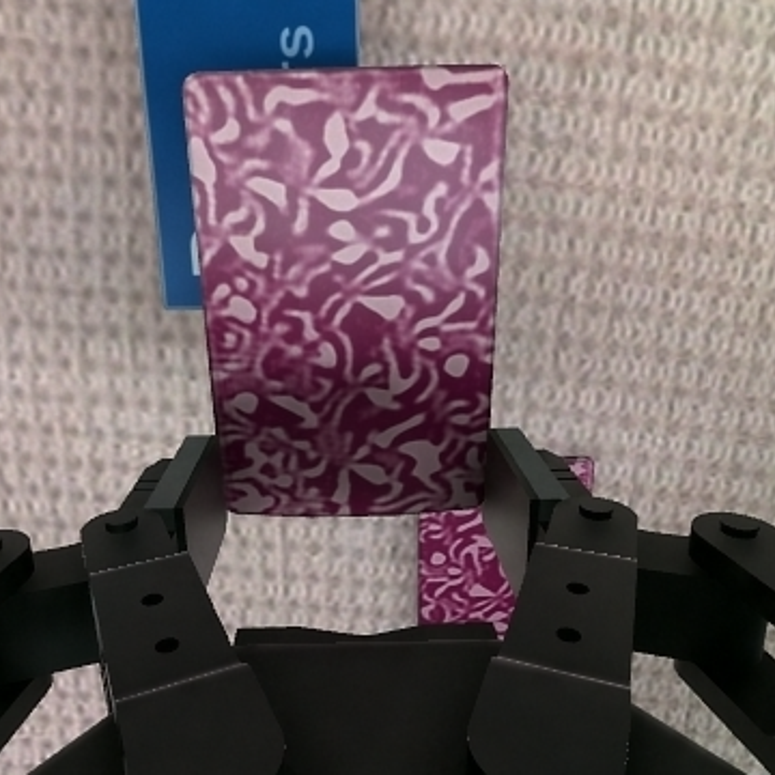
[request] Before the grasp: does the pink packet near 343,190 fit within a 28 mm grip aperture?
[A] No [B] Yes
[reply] [A] No
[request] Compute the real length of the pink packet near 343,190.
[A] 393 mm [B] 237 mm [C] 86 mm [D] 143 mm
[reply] [C] 86 mm
